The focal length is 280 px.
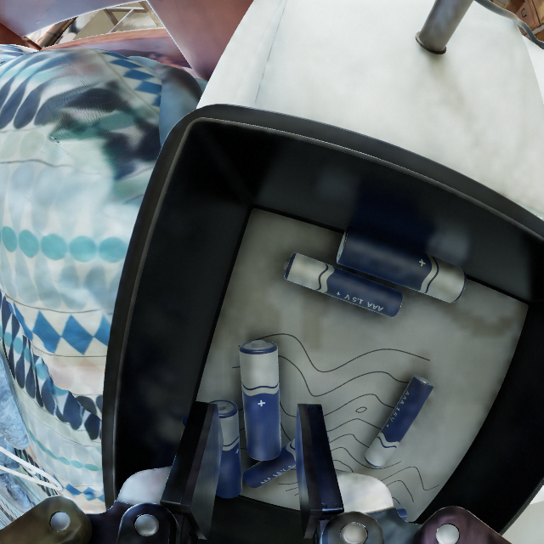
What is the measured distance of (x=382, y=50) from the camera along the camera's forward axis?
3.50 inches

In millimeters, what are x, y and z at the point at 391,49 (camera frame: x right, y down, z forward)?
(54, -101, 88)

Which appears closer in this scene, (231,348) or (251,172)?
(251,172)

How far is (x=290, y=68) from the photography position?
9.4 centimetres

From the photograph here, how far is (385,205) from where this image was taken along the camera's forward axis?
7.3 centimetres

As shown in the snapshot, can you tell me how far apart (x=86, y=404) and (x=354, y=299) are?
0.238 meters

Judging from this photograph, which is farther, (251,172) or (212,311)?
(212,311)

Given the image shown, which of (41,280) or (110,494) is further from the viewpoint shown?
(41,280)

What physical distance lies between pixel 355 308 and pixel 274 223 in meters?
0.045

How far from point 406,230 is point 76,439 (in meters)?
0.333

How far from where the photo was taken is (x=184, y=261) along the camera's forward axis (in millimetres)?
78

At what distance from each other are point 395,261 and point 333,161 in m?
0.042

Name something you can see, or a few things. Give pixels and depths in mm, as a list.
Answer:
- large battery [262,388]: 92 mm
- small battery [320,281]: 93 mm

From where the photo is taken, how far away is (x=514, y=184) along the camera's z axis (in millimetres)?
83

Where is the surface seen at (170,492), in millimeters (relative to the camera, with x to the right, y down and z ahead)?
(-22, 47, 43)

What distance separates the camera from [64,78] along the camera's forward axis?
0.121 meters

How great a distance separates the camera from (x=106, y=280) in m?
0.157

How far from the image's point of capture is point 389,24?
3.45 inches
